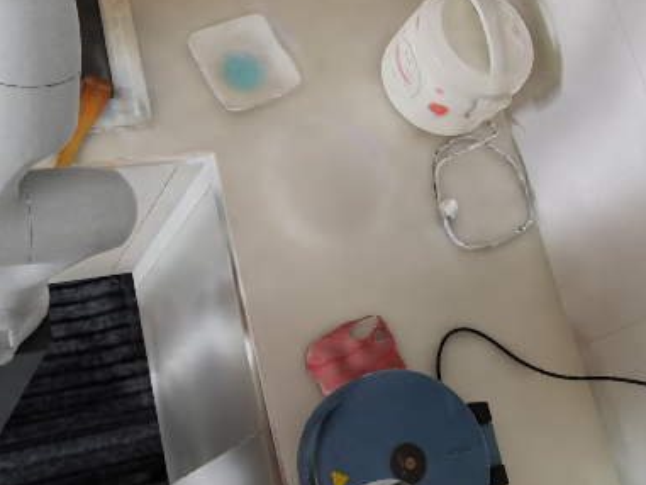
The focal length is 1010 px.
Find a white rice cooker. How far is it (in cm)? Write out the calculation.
Location: (446, 46)
Edge pixels: (409, 120), (507, 3)
Span in pixels = √((507 - 409)² + (120 - 3)²) = 153 px
True span ≈ 27.9 cm
Distance = focal length × true span / span in pixels = 1010 × 27.9 / 153 = 184.2 cm
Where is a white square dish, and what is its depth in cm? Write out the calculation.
Location: (263, 61)
Edge pixels: (225, 22), (265, 101)
Span in pixels = √((265 - 225)² + (101 - 22)²) = 89 px
True span ≈ 16.3 cm
Distance = focal length × true span / span in pixels = 1010 × 16.3 / 89 = 185.0 cm
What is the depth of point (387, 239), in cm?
177.6
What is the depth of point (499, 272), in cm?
185.6
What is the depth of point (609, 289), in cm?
177.5
